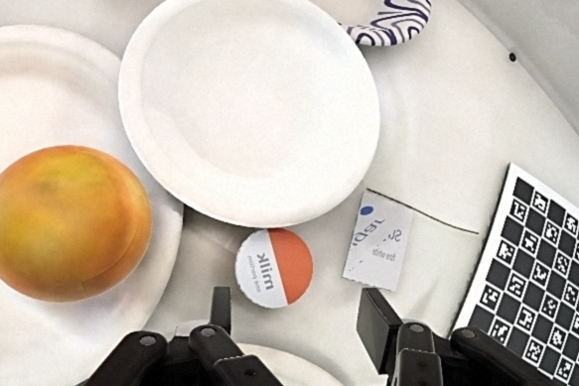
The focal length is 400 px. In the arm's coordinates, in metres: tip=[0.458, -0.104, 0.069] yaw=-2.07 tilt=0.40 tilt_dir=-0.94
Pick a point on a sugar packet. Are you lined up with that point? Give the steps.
Sugar packet: at (375, 267)
Spot straight below the gripper: (268, 296)
Error right in the image ~ 0.081 m
Error up in the image ~ 0.016 m
Image right, in the arm's axes = (cos(yaw), sin(yaw)) = (cos(-2.07), sin(-2.07)) = (-0.479, -0.878)
Image up, in the arm's axes = (-sin(yaw), cos(yaw)) = (0.878, -0.479)
Move = error right * image right + error up * image up = 0.081 * (-0.479, -0.878) + 0.016 * (0.878, -0.479) = (-0.025, -0.079) m
New position = tip + move = (0.458, -0.104) + (-0.025, -0.079) = (0.433, -0.183) m
Distance to move = sqrt((-0.025)**2 + (-0.079)**2) = 0.083 m
Lined up (within 0.02 m)? 0.083 >= 0.02, so no
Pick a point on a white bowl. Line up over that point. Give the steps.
White bowl: at (222, 75)
Spot straight below the gripper: (268, 296)
Error right in the image ~ -0.026 m
Error up in the image ~ 0.135 m
Image right, in the arm's axes = (cos(yaw), sin(yaw)) = (cos(-2.07), sin(-2.07)) = (-0.479, -0.878)
Image up, in the arm's axes = (-sin(yaw), cos(yaw)) = (0.878, -0.479)
Move = error right * image right + error up * image up = -0.026 * (-0.479, -0.878) + 0.135 * (0.878, -0.479) = (0.131, -0.042) m
New position = tip + move = (0.458, -0.104) + (0.131, -0.042) = (0.589, -0.146) m
Distance to move = sqrt(0.131**2 + (-0.042)**2) = 0.138 m
Already lined up (within 0.02 m)? 0.138 >= 0.02, so no
